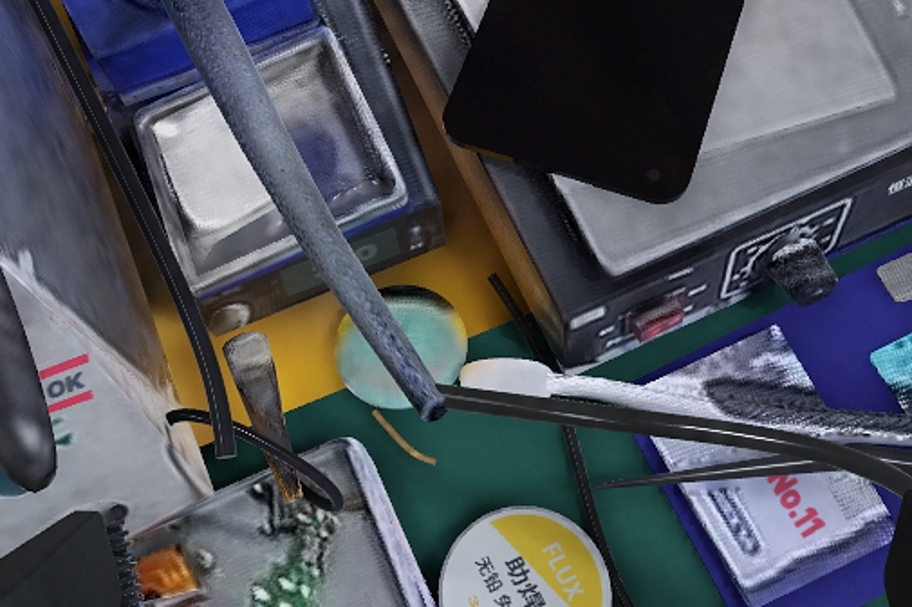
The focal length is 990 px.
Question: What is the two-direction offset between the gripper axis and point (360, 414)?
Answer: Left: 4.0 cm, down: 11.2 cm

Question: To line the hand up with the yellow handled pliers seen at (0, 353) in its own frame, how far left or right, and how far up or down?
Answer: Left: 8.8 cm, down: 1.8 cm

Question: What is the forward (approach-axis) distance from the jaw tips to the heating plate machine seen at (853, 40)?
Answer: 21.8 cm

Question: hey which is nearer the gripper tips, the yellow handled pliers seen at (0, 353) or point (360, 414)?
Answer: The yellow handled pliers seen at (0, 353)

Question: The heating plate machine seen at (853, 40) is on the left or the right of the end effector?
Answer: Right

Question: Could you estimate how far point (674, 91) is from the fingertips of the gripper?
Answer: 20.9 cm

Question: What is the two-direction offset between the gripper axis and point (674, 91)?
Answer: Right: 5.4 cm, down: 1.5 cm

